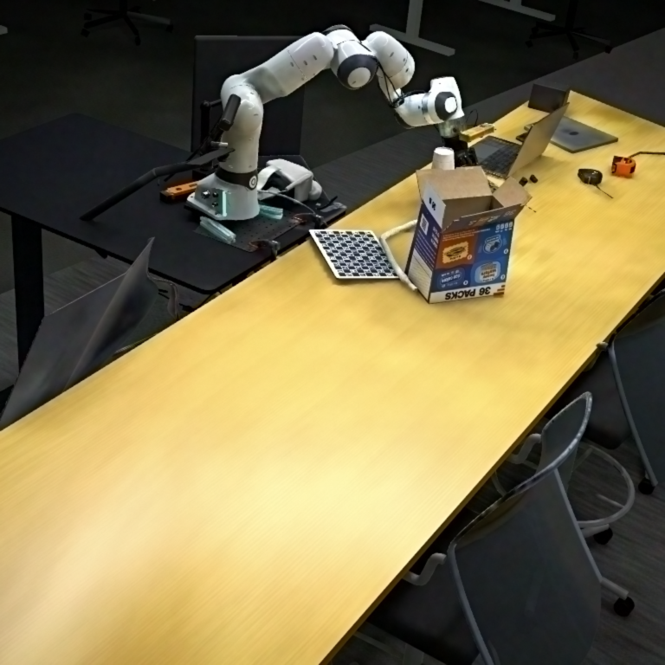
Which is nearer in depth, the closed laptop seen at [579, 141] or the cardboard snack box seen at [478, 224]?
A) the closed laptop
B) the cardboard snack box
B
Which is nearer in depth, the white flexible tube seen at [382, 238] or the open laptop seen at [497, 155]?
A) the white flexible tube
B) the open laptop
A
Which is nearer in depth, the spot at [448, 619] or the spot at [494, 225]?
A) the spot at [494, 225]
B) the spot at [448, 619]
B
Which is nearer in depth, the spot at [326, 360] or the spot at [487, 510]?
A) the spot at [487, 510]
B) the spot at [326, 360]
A
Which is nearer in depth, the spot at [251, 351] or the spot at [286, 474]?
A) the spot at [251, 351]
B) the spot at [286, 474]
B
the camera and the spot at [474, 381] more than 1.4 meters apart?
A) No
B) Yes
B
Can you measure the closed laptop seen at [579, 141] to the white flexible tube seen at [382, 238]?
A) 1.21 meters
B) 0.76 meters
A
